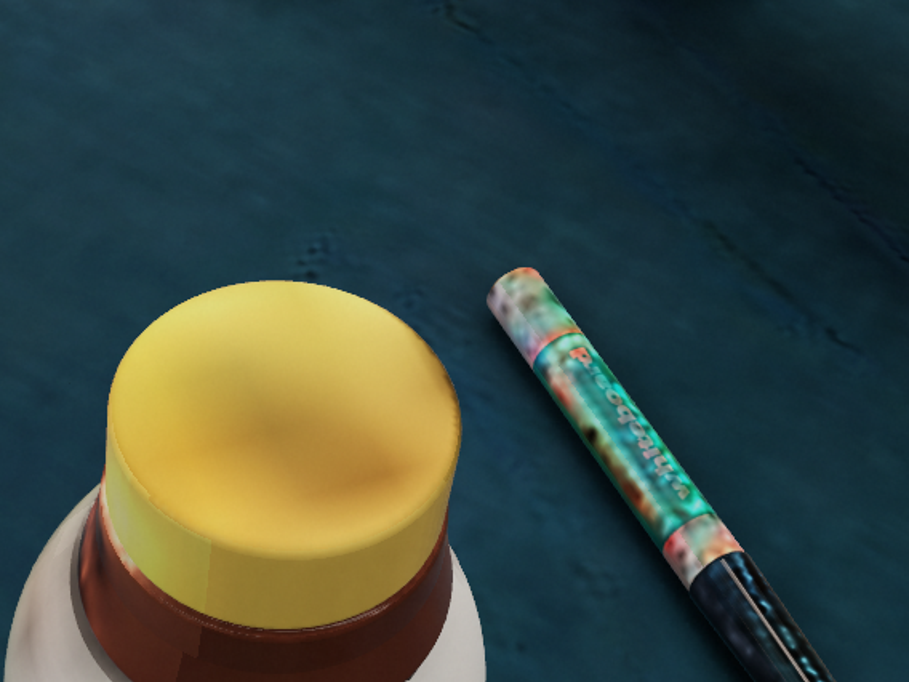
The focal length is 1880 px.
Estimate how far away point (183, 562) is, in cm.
20.6
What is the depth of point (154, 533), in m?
0.207
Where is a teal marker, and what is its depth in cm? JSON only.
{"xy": [639, 471], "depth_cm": 46.6}
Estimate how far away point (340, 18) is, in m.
0.606
